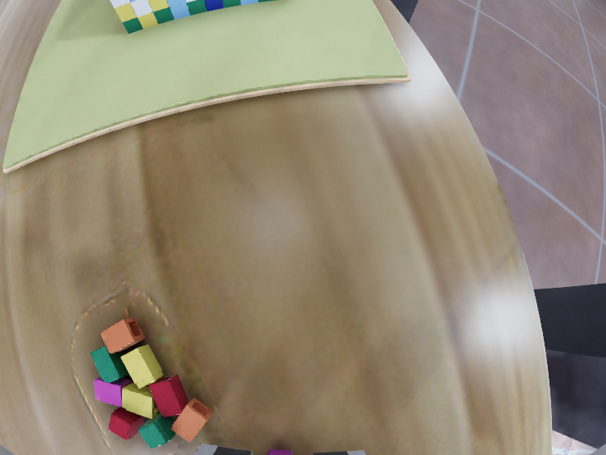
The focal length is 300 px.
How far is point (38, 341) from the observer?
81mm

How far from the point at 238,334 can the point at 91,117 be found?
0.103 m

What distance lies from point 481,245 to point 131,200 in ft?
0.411

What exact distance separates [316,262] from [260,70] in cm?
7.3

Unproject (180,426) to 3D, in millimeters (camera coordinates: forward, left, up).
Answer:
(71, 37, -60)

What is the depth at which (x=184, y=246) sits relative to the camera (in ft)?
0.300

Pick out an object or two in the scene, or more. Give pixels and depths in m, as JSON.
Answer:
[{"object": "yellow-green board", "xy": [160, 65], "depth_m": 0.102}, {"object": "loose green brick", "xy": [103, 361], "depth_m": 0.074}, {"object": "red brick", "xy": [169, 399], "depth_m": 0.073}, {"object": "loose orange brick", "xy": [190, 420], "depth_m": 0.072}, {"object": "loose yellow brick", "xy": [144, 374], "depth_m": 0.074}, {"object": "loose magenta brick", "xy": [104, 389], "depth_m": 0.072}]

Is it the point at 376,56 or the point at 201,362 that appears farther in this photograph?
the point at 376,56

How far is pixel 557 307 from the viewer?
28.8 cm

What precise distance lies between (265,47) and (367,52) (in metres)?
0.041

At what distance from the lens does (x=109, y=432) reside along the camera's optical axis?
0.076m

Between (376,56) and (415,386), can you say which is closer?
(415,386)

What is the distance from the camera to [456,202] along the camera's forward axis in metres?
0.098

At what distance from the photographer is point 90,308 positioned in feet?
0.280

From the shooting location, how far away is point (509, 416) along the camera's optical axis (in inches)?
3.20

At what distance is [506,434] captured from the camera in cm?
8.0

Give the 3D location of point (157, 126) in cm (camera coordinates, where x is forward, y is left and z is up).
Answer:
(10.0, 5.5, 3.8)
